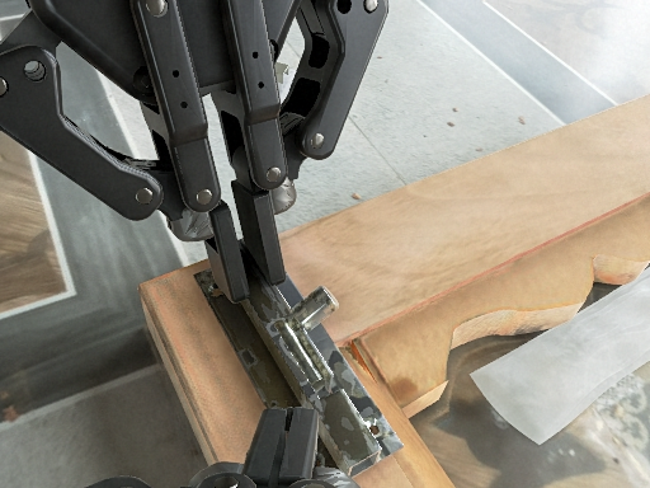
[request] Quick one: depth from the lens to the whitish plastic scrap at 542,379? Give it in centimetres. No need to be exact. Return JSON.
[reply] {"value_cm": 24}
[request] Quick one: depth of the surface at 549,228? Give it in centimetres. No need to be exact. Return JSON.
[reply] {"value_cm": 27}
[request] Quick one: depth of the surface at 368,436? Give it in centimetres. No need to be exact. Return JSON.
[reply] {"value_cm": 18}
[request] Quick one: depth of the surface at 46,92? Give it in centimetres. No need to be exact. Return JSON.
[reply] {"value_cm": 15}
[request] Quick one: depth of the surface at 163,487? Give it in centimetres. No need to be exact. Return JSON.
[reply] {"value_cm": 21}
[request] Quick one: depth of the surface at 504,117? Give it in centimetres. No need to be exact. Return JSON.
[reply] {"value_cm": 37}
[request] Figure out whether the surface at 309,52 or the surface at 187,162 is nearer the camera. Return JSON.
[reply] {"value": "surface at 187,162"}
